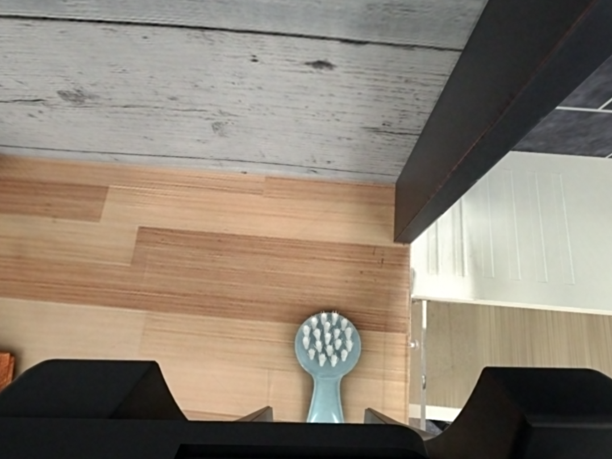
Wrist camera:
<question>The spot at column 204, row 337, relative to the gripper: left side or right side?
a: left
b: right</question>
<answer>a</answer>
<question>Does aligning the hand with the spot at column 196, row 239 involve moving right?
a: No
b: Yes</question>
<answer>a</answer>
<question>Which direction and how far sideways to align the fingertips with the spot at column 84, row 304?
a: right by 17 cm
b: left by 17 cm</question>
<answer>b</answer>
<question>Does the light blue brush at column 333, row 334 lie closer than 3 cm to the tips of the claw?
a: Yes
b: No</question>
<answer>b</answer>
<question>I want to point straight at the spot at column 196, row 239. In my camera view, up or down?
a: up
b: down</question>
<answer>a</answer>
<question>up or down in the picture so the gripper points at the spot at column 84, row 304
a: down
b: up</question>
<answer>b</answer>
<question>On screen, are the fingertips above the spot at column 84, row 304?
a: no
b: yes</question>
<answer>a</answer>
